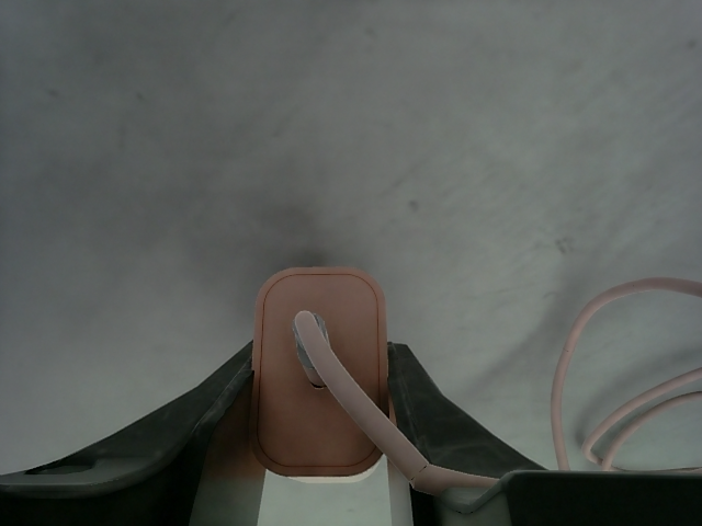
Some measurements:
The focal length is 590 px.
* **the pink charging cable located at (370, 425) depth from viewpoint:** 7.0 cm
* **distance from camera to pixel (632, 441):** 23.4 cm
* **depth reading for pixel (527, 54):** 12.5 cm
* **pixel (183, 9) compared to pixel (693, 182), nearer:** pixel (183, 9)
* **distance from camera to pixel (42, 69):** 12.5 cm
